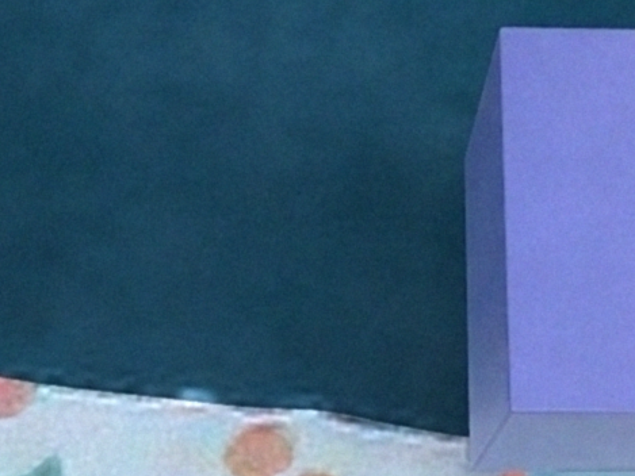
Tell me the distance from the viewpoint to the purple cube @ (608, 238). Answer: ~25.5cm
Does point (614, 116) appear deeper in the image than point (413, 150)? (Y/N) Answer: N
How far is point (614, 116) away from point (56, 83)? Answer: ~26.9cm
